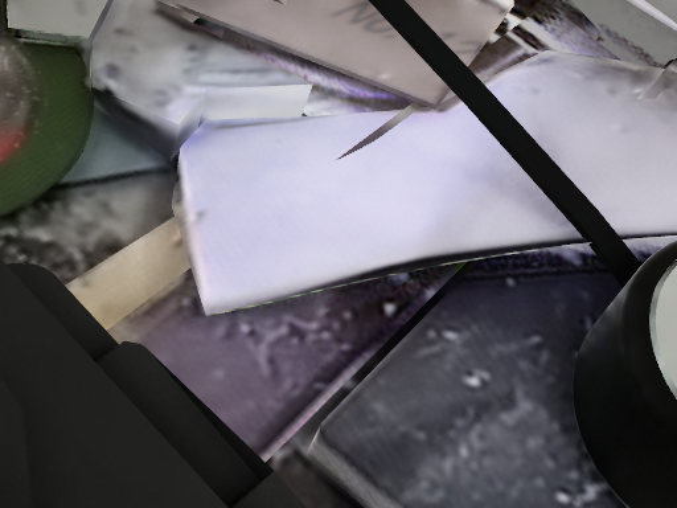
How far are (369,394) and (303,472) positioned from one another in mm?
19

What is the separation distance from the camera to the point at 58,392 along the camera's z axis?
5.06 inches

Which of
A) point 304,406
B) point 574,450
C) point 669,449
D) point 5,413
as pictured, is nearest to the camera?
point 5,413

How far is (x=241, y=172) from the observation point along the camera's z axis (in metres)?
0.300

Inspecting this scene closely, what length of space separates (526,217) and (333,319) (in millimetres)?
49

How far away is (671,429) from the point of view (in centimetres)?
20.5

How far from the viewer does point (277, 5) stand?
33.0 centimetres

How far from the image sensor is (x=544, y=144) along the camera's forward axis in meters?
0.271

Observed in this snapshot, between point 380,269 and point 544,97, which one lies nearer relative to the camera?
point 380,269

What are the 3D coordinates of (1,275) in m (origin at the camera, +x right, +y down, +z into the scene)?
(-0.038, 0.002, 0.134)

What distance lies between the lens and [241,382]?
0.251 meters

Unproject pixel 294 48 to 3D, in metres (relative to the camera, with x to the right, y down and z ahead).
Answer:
(-0.012, -0.055, 0.319)

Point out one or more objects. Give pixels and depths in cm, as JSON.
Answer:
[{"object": "black tape measure", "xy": [644, 435], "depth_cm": 21.0}]

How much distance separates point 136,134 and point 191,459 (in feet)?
0.627

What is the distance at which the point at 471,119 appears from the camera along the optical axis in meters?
0.291

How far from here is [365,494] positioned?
0.727ft

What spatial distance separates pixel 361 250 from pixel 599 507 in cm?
6.9
